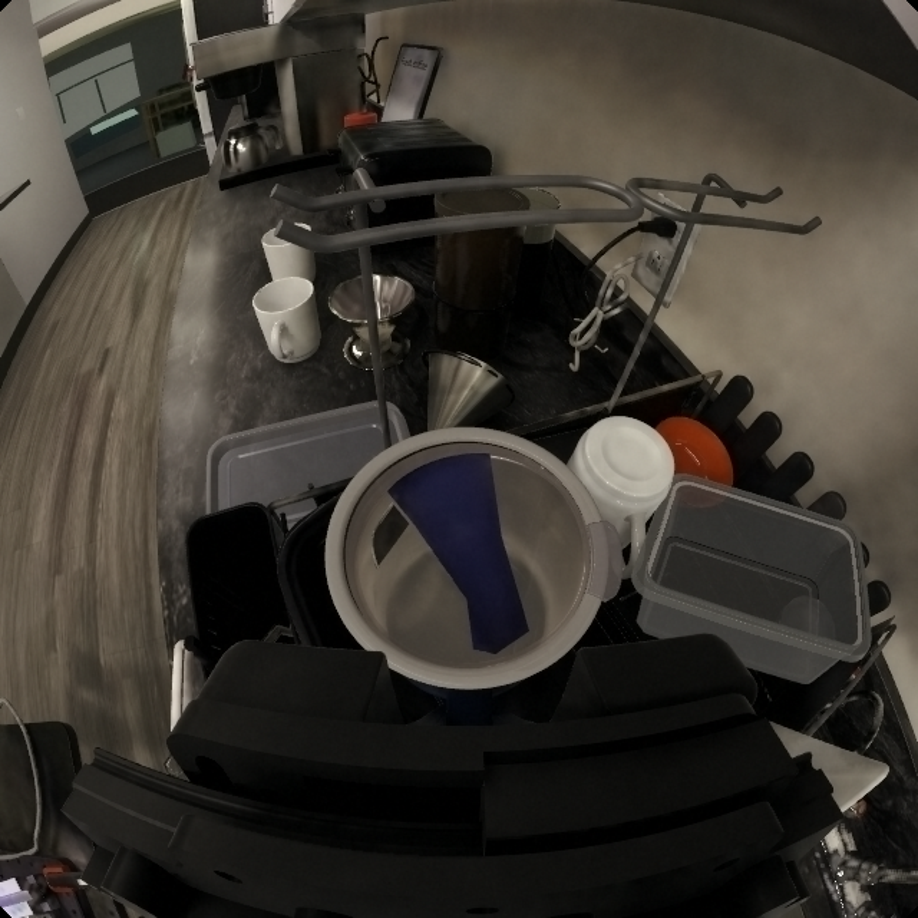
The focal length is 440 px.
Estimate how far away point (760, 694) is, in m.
0.306
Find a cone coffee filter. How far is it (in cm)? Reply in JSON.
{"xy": [451, 382], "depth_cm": 42.6}
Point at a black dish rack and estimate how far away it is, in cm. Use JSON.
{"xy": [646, 402], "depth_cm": 34.2}
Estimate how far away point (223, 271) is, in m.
0.684
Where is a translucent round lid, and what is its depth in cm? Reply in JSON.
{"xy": [420, 540], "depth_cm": 14.6}
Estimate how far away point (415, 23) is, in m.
0.715
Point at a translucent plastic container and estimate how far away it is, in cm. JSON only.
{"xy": [755, 611], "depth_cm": 28.1}
